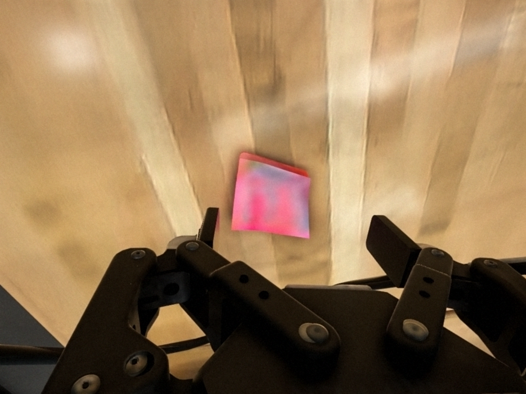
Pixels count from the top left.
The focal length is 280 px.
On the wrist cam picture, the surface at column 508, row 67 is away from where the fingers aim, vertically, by 8 cm up.
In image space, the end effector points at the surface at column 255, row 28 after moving up.
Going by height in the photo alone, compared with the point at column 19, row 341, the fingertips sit higher.
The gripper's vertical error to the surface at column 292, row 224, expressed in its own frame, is 3 cm down.
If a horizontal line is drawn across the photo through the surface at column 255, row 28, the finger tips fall below it.
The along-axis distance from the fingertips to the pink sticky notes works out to 5 cm.
